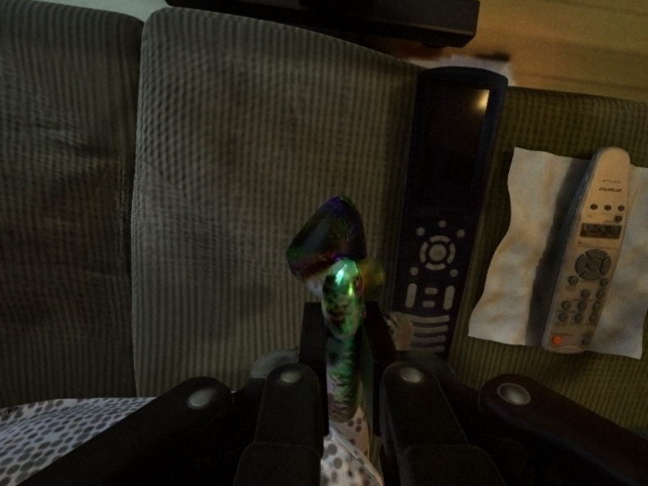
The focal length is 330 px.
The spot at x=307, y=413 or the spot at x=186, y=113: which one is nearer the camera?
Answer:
It looks like the spot at x=307, y=413 is nearer.
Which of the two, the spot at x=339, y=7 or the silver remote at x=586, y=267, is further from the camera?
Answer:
My answer is the spot at x=339, y=7.
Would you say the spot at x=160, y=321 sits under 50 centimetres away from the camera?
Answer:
Yep
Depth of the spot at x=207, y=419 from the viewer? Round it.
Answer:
Depth: 6 centimetres.
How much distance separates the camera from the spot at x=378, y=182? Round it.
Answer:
26 centimetres from the camera.
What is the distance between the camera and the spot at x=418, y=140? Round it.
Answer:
Around 23 centimetres.
